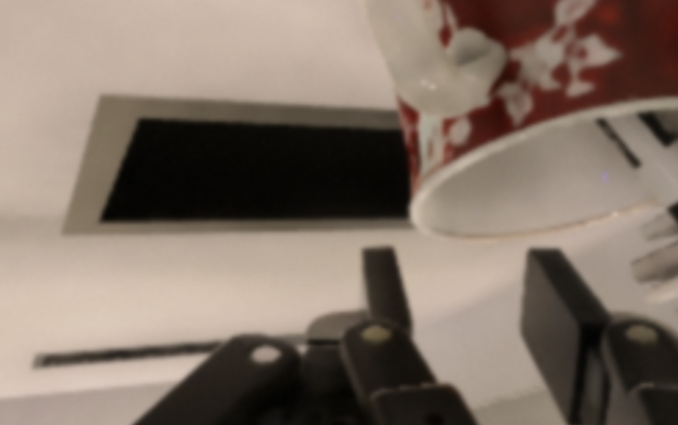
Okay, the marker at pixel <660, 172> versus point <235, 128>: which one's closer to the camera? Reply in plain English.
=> The marker at pixel <660, 172> is closer.
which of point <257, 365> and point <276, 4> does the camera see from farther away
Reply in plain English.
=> My answer is point <276, 4>.
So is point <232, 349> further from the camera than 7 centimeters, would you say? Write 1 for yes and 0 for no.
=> 1
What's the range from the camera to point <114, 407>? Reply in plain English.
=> The depth is 96.2 centimeters.
